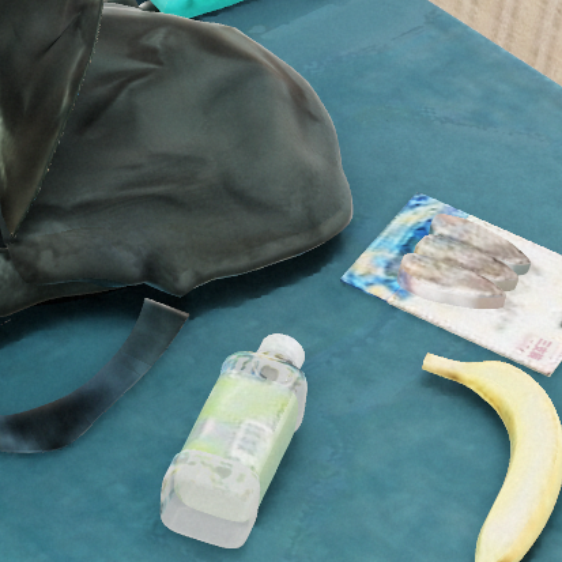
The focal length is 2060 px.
[request] Depth reading at the clear bottle located at (267, 418)? No need to be exact. Answer in a sentence.
[reply] The z-distance from the camera to the clear bottle located at (267, 418) is 1.3 meters.
[request] The clear bottle located at (267, 418) is how far from the spot at pixel (340, 304)? No need to be exact. Answer in a sentence.
[reply] The segment joining the spot at pixel (340, 304) and the clear bottle located at (267, 418) has a length of 0.2 meters.
[request] Depth reading at the yellow banana located at (543, 467)? No need to be exact. Answer in a sentence.
[reply] The photo places the yellow banana located at (543, 467) at a depth of 1.3 meters.
[request] How far is the spot at pixel (30, 3) located from the yellow banana located at (543, 467)? No need to be exact. Answer in a sentence.
[reply] From the spot at pixel (30, 3) to the yellow banana located at (543, 467) it is 0.5 meters.
[request] What is the distance between the spot at pixel (64, 218) and the spot at pixel (208, 261), measured point to point? No need to be exact. Answer in a sentence.
[reply] Measured point to point, the spot at pixel (64, 218) and the spot at pixel (208, 261) are 0.1 meters apart.
[request] How far off is the spot at pixel (64, 218) from whoever took this picture? No need to be exact. Answer in a sentence.
[reply] The camera sees the spot at pixel (64, 218) at a depth of 1.4 meters.
[request] The spot at pixel (340, 304) — depth? No need to be exact. Answer in a sentence.
[reply] The distance from the camera to the spot at pixel (340, 304) is 1.5 meters.
